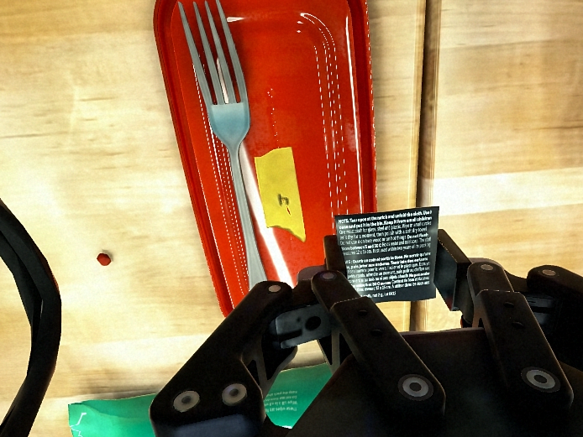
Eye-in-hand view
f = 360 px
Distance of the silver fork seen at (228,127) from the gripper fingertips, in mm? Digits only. 115
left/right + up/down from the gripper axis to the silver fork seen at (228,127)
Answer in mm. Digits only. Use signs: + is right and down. [-81, -50]
